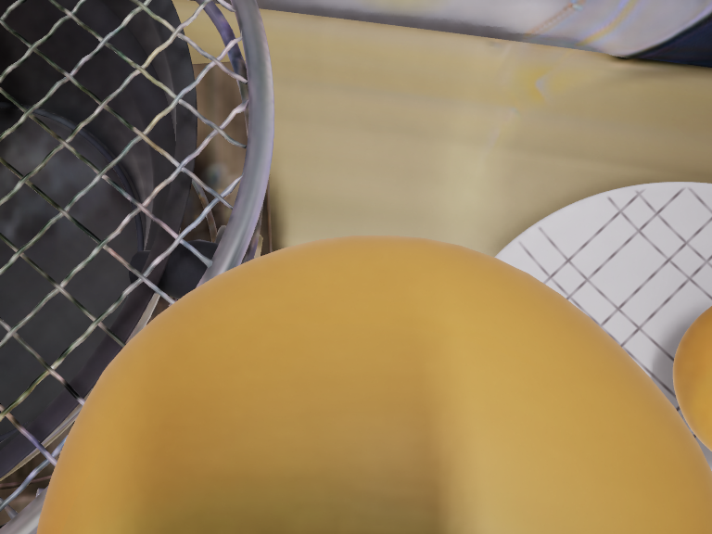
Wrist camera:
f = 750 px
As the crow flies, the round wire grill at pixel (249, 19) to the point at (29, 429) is 5 inches.
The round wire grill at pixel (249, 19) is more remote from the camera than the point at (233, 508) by 6 inches.
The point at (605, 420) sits 3 inches from the camera.
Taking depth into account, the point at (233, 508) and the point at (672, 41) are 15 inches apart.
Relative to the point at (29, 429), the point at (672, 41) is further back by 8 inches.
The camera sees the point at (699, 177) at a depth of 15 inches.
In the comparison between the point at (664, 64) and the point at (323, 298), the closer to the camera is the point at (323, 298).
